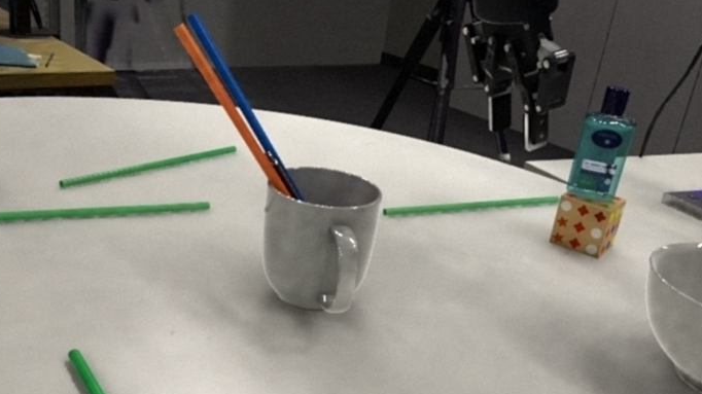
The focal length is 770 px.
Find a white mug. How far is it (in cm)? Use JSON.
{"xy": [328, 269], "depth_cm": 58.5}
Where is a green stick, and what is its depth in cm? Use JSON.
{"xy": [415, 209], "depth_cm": 84.5}
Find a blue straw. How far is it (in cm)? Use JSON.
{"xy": [242, 105], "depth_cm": 60.0}
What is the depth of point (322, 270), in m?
0.584
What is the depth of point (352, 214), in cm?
57.0
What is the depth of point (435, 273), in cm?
71.4
